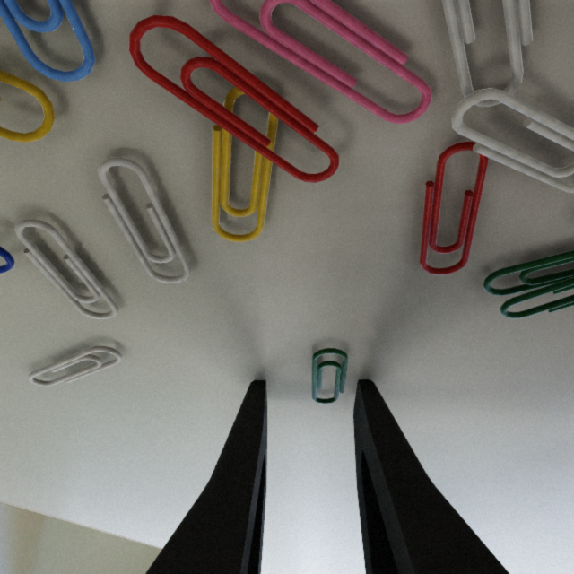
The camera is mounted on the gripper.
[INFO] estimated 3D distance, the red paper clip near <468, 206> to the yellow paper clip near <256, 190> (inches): 1
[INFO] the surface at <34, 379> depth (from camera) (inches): 5
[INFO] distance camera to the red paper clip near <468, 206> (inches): 3
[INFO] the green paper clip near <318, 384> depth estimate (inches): 5
